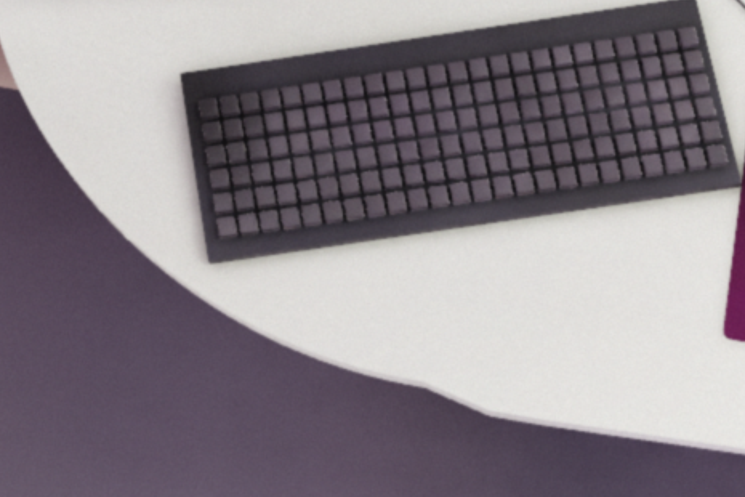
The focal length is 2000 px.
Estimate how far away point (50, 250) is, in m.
2.561
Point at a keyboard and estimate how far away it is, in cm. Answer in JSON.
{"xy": [651, 122], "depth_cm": 174.4}
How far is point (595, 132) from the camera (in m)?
1.746
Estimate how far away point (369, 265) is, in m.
1.739
